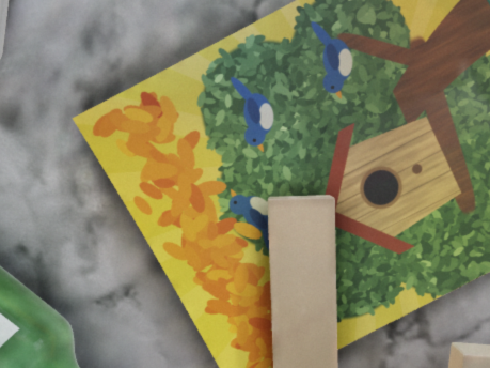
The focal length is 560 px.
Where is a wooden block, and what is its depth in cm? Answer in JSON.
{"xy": [313, 340], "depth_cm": 21.3}
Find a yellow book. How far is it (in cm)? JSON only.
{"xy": [400, 105], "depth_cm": 21.8}
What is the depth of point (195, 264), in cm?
22.4
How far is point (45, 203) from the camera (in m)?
0.23
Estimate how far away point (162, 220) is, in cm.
22.0
